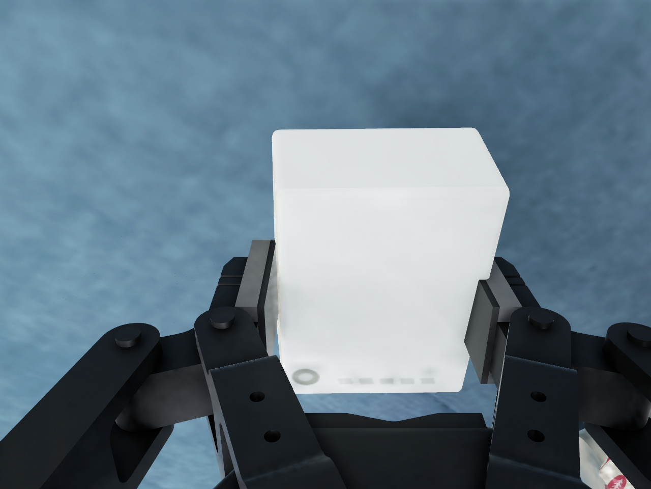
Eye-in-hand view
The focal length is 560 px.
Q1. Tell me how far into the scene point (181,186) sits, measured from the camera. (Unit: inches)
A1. about 9.6 in

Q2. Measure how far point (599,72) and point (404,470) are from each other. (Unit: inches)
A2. about 7.2 in

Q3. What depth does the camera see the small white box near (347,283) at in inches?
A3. about 5.4 in

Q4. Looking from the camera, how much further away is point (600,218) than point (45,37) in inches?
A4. about 1.9 in

